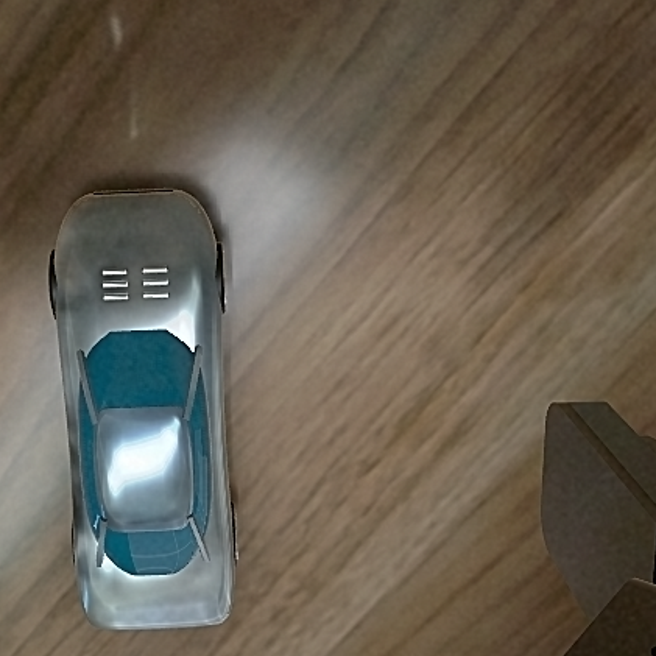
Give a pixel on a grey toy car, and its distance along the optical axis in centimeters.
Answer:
[147,379], 19.4 centimeters

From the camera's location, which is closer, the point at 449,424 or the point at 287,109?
the point at 287,109

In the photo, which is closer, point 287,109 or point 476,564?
point 287,109

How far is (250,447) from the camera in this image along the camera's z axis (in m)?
0.220

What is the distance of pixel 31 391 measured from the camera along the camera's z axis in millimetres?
212

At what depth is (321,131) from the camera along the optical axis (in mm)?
201

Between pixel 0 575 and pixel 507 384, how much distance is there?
11.3cm

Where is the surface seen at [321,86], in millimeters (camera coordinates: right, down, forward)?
(-1, -45, 199)

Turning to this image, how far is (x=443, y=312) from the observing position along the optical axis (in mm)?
215

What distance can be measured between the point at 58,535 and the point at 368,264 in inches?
3.40

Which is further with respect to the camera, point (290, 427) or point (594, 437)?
point (290, 427)

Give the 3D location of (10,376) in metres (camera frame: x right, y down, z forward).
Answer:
(-0.064, 0.010, 0.210)

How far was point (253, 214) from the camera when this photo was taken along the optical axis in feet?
0.672

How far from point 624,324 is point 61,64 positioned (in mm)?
122

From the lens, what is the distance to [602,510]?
130 mm

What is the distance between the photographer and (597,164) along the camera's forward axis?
0.209 meters

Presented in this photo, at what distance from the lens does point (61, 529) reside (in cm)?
22.2

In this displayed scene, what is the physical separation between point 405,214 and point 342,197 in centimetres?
1.3
